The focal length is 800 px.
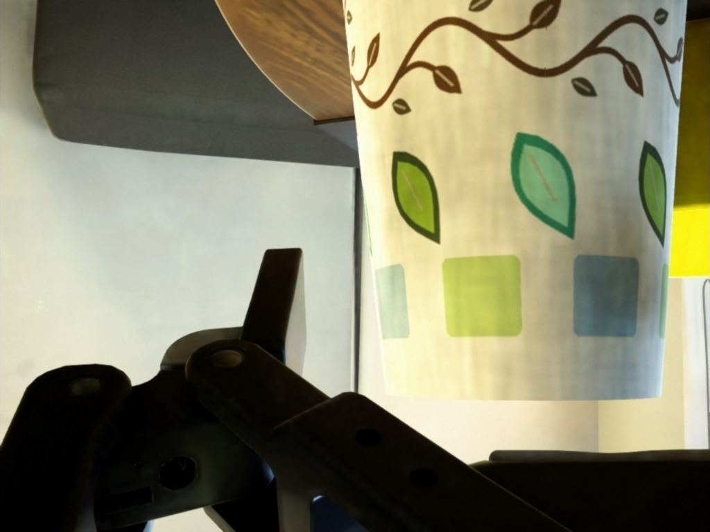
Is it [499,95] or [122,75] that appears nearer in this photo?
[499,95]

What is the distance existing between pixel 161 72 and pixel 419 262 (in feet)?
4.111

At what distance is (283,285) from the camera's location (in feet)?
0.453

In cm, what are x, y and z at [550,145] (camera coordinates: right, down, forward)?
(3.7, -2.3, 15.1)

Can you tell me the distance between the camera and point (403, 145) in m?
0.163

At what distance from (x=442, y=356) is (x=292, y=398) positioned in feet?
0.197

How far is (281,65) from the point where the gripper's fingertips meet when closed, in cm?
15.4

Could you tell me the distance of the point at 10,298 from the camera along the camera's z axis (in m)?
1.517

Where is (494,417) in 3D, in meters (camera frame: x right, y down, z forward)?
(0.306, 0.331, 1.758)

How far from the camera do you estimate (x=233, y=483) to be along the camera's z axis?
0.116 metres

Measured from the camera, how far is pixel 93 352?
1545mm

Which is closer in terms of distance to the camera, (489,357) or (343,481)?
(343,481)

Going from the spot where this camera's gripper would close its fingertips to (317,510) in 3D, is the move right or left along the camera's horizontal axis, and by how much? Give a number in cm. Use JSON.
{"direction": "left", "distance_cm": 3.7}

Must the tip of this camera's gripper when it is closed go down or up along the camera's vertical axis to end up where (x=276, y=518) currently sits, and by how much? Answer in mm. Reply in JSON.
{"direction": "down", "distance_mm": 37}

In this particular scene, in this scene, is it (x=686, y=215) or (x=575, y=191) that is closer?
(x=575, y=191)

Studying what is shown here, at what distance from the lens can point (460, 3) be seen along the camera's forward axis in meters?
0.155

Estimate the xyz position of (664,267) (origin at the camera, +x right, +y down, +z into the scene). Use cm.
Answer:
(6.4, 0.0, 16.5)

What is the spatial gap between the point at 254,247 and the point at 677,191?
146.8cm

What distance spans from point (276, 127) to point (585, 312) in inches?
50.46

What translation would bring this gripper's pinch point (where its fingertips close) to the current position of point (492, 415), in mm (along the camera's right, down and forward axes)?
(269, 329, 1587)

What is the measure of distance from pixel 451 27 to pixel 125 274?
1.498 m

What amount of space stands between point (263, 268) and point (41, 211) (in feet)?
5.012

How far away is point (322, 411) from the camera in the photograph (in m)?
0.094

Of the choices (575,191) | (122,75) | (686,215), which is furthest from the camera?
(122,75)

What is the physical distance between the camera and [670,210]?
0.550 ft

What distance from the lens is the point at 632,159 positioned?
0.156 m

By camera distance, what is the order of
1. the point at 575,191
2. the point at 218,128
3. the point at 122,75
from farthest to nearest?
the point at 218,128 → the point at 122,75 → the point at 575,191
